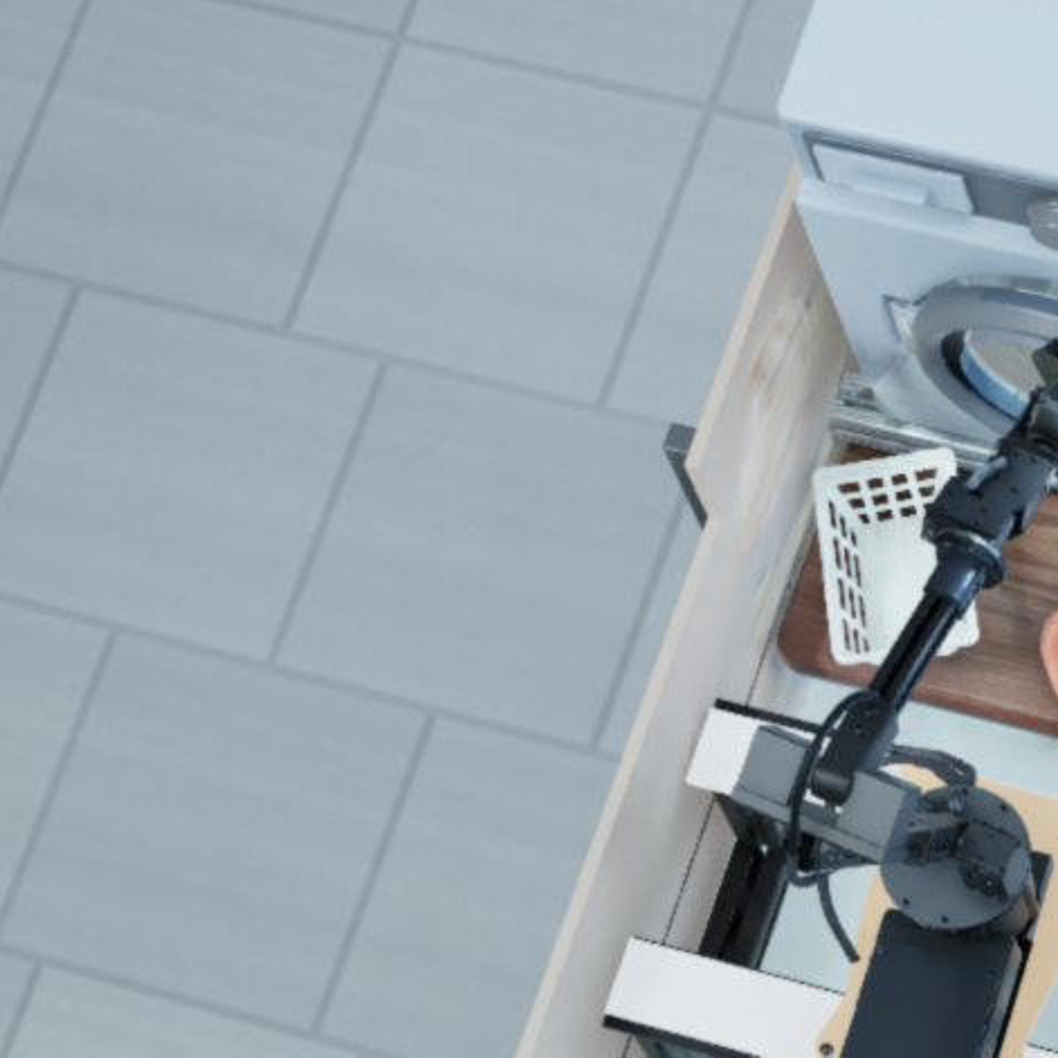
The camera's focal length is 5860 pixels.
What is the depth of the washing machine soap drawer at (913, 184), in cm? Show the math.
Physical size: about 10.1 cm
Edges: (817, 163), (967, 196)
Size in pixels = sqrt((967 - 817)^2 + (196 - 163)^2) = 154 px
Distance from the camera = focal length * physical size / size in pixels = 5860 * 10.1 / 154 = 384.3 cm
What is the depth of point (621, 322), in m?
5.183
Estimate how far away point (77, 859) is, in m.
5.071
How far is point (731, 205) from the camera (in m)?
5.210
